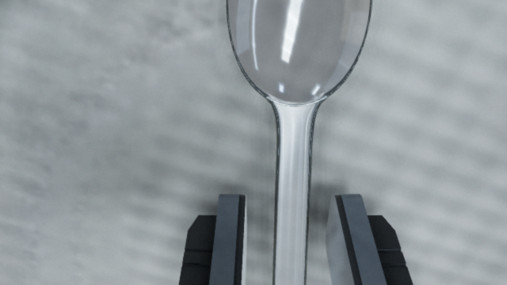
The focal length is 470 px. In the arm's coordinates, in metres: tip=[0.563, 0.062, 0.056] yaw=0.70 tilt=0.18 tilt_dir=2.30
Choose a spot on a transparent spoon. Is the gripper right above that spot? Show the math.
Transparent spoon: at (291, 43)
Going straight down, the gripper lands at: (287, 220)
Gap right in the picture ≈ -0.001 m
Gap up in the picture ≈ 0.048 m
Picture right, in the arm's axes = (cos(yaw), sin(yaw)) = (cos(0.70), sin(0.70)) = (0.765, 0.644)
Picture up, in the arm's axes = (-sin(yaw), cos(yaw)) = (-0.644, 0.765)
Move = gap right * picture right + gap up * picture up = -0.001 * (0.765, 0.644) + 0.048 * (-0.644, 0.765) = (-0.032, 0.036) m
Goal = tip + move = (0.563, 0.062) + (-0.032, 0.036) = (0.531, 0.098) m
Distance to move = sqrt((-0.032)^2 + 0.036^2) = 0.048 m
Lined up (within 0.02 m)? 0.048 >= 0.02, so no
